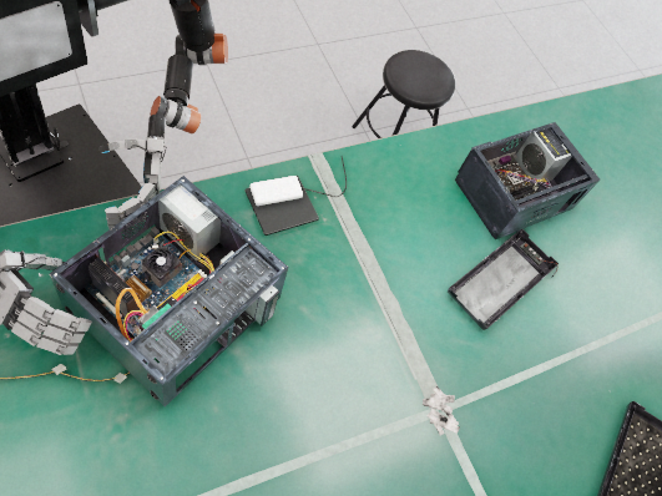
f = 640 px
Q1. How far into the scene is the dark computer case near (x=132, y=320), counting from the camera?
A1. Approximately 5.3 feet.

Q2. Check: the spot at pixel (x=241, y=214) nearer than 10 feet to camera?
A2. Yes.

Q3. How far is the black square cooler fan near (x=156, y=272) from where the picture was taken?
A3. Approximately 5.3 feet.

